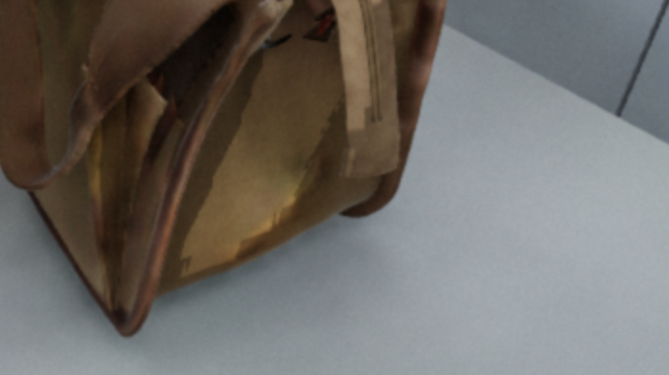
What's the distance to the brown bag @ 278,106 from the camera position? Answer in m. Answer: 0.345
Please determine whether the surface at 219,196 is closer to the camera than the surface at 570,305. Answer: Yes
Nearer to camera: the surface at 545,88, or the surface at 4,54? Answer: surface at 4,54
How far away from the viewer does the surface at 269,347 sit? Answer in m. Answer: 0.386
